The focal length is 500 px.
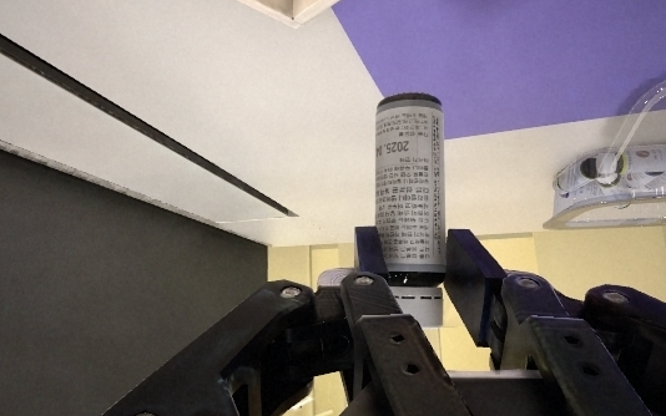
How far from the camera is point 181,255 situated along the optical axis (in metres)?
0.787

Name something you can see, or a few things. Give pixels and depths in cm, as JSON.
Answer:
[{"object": "grey banded bottle", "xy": [400, 202], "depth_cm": 16.1}]

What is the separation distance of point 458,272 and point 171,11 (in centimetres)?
22.0

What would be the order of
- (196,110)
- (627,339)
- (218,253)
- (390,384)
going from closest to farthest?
(390,384), (627,339), (196,110), (218,253)

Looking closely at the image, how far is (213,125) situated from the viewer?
43.6 centimetres

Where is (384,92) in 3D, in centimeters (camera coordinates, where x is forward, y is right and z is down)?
(38.1, 3.9, -8.8)

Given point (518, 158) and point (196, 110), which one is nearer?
point (196, 110)

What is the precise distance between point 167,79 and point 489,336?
29.8 cm

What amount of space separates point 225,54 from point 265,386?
0.254m

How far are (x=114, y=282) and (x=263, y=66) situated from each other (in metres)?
0.420

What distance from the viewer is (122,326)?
63.7 centimetres

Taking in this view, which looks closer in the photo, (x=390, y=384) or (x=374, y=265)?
(x=390, y=384)

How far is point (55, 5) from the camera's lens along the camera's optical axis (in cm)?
26.6

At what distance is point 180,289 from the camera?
776mm

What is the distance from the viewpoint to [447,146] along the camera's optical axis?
0.508 meters

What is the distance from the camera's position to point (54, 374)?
0.523 meters

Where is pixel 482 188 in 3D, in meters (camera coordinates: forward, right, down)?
(0.677, 0.200, -0.026)

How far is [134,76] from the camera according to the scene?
34.6cm
